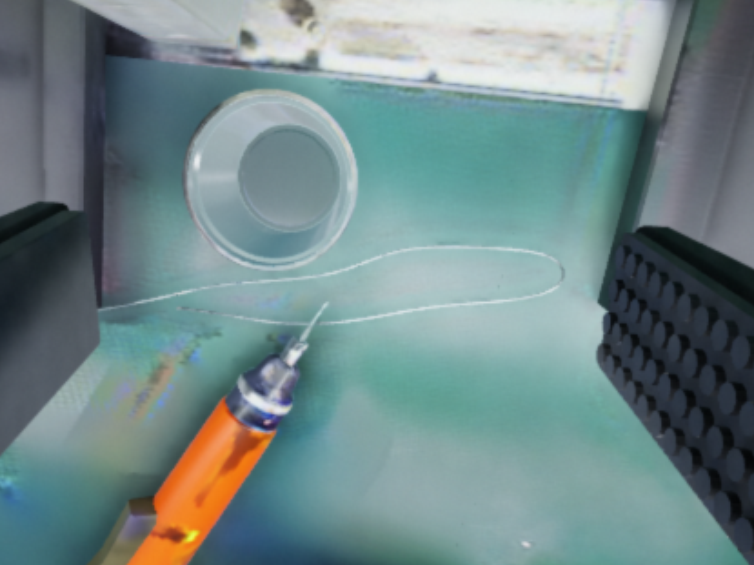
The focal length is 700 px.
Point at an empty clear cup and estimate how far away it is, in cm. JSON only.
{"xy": [253, 168], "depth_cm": 30.5}
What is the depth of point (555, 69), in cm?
28.4
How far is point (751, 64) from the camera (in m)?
0.264
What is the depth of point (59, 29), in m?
0.277
